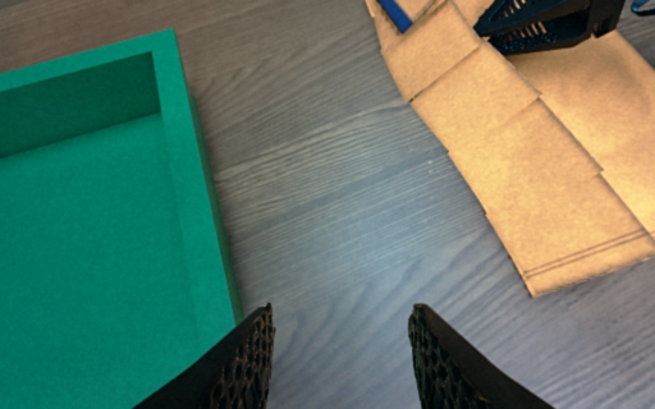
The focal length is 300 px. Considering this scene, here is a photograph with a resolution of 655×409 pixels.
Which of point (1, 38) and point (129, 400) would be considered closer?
point (129, 400)

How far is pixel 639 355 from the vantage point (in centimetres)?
22.9

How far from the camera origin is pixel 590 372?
0.226 meters

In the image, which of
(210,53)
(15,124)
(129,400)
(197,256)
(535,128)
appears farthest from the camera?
(210,53)

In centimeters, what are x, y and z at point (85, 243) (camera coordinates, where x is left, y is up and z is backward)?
(22.3, -3.6, -27.4)

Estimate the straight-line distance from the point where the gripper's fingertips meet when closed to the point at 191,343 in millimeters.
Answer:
199

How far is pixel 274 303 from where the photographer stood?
0.253m

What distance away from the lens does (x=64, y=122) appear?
0.979 feet

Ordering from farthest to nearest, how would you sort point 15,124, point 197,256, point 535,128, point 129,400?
point 15,124
point 535,128
point 129,400
point 197,256

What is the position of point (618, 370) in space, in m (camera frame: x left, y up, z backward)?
(-0.221, -0.126, -0.226)

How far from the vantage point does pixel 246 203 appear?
288 millimetres

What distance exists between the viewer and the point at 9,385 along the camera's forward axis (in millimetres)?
233

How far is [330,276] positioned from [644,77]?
0.396 m

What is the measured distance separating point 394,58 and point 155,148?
27.7 cm

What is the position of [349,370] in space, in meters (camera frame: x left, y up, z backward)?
(-0.017, -0.129, -0.233)

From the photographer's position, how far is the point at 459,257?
0.858 ft

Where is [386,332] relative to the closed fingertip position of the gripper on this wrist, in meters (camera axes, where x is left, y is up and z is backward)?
(-0.044, -0.066, -0.147)

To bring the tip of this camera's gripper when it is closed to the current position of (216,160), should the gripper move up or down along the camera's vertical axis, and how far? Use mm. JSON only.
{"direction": "up", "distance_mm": 84}

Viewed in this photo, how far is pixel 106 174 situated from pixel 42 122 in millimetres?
75

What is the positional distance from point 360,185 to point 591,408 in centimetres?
24.3

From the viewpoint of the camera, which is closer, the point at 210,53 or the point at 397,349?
the point at 397,349

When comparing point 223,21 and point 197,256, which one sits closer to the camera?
point 197,256

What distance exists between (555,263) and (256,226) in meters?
0.254

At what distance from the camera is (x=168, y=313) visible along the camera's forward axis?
24.9 centimetres

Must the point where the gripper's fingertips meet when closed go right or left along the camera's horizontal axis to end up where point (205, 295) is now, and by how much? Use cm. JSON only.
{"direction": "left", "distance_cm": 8.0}

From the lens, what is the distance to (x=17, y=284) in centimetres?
26.2

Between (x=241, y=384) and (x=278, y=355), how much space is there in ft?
0.633
